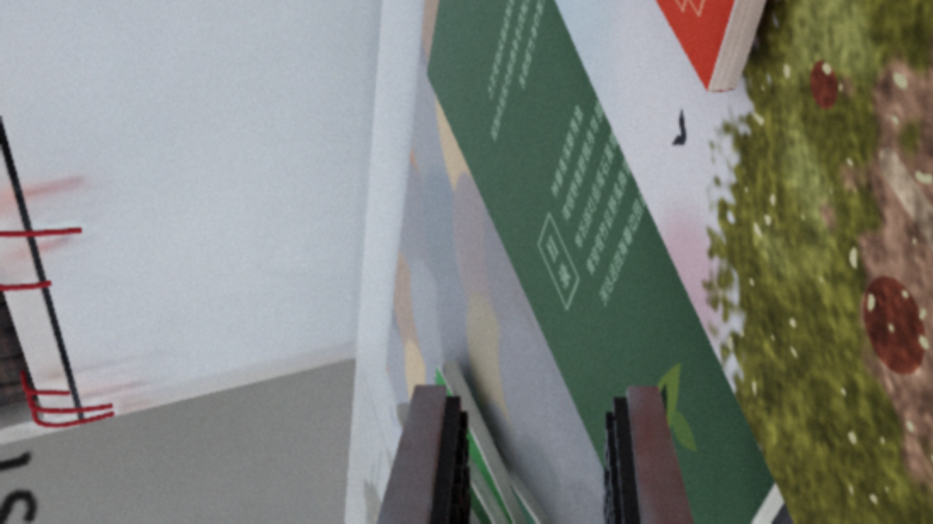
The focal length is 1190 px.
[request] With respect to the gripper, is the surface at (450, 31) located on the left or on the right?
[reply] Looks like left.
[request] With respect to the gripper, is the surface at (843, 50) located on the left or on the right?
[reply] Looks like right.
[request] how far left or right do the fingers have to go to be in line with the green book @ (525, 497)
[reply] About 0.6 cm to the left.
